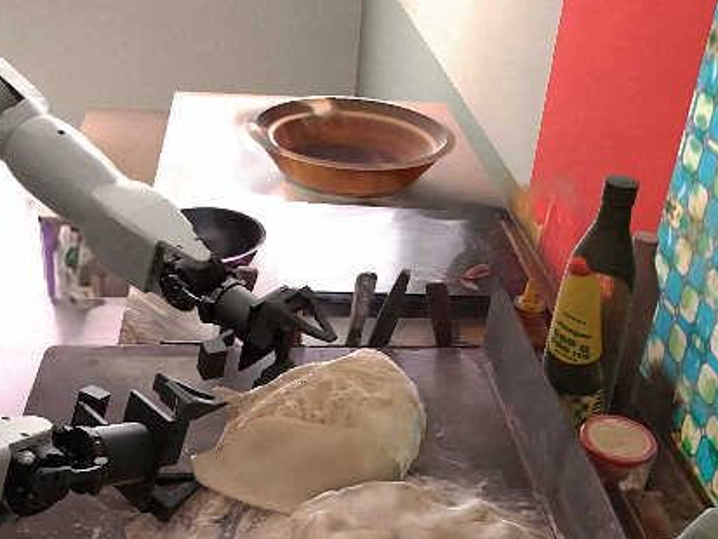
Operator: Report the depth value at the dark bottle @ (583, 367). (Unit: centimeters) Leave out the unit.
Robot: 95.3
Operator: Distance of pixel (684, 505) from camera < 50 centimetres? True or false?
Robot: False.
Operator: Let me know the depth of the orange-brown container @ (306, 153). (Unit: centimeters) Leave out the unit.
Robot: 179.3
